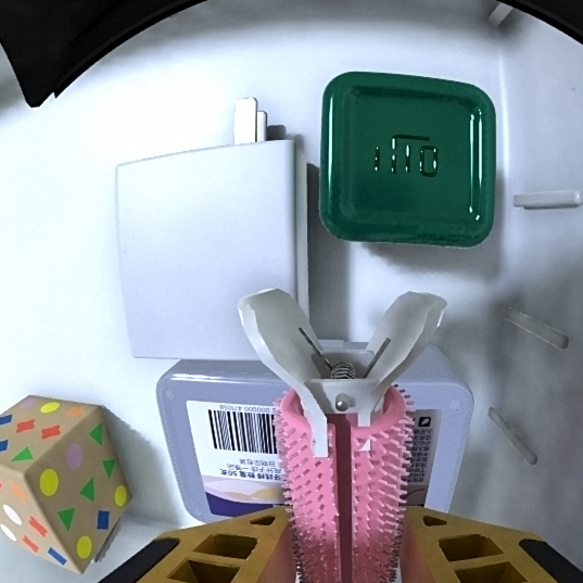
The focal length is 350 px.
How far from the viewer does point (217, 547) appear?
2.45 inches

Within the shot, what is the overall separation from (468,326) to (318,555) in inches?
3.46

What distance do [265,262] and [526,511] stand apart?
111 mm

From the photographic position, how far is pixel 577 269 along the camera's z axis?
0.069 m

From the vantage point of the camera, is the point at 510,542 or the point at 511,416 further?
the point at 511,416

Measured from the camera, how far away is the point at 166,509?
0.484ft

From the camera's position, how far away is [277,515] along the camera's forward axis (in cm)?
7.3

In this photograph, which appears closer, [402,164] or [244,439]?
[402,164]

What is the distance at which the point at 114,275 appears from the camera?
12.7 cm

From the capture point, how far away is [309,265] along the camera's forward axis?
0.378 ft

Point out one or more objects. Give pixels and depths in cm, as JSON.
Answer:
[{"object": "white power adapter", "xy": [182, 248], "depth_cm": 9.0}, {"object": "pink roller", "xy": [360, 491], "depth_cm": 5.5}, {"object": "brown patterned cube", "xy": [62, 467], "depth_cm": 10.6}, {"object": "green rounded block", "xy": [423, 187], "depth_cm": 6.9}]

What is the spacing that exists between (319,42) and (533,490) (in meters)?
0.162

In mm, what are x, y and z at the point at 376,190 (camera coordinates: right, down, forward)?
(17, -21, 71)

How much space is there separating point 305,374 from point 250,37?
115 millimetres

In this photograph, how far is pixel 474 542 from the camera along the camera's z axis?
0.053 m

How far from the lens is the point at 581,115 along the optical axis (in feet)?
0.201

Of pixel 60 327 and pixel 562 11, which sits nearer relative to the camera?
pixel 562 11

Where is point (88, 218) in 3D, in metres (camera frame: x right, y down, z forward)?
(-0.081, -0.031, 0.124)
